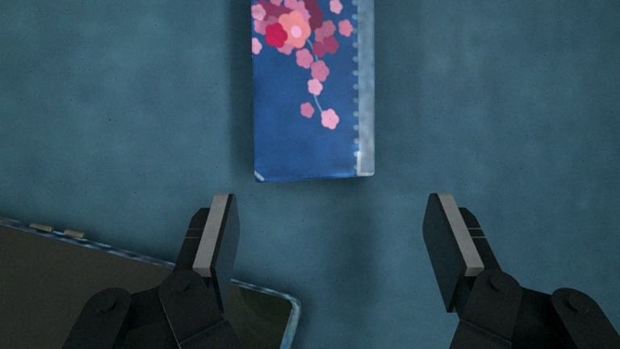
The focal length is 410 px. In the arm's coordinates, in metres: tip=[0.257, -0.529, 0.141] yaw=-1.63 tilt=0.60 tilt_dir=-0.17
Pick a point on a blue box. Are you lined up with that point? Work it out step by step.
Blue box: pixel (333, 135)
Where the gripper would land if lowered straight down: (319, 197)
Error right in the picture ≈ 0.001 m
Error up in the picture ≈ 0.028 m
Picture right, in the arm's axes = (cos(yaw), sin(yaw)) = (cos(-1.63), sin(-1.63)) = (-0.059, -0.998)
Picture up, in the arm's axes = (-sin(yaw), cos(yaw)) = (0.998, -0.059)
Move = error right × picture right + error up × picture up = 0.001 × (-0.059, -0.998) + 0.028 × (0.998, -0.059) = (0.028, -0.003) m
New position = tip + move = (0.257, -0.529) + (0.028, -0.003) = (0.285, -0.532) m
Length of the move = √(0.028² + (-0.003)²) = 0.028 m
Lined up (within 0.02 m)? 0.028 ≥ 0.02, so no
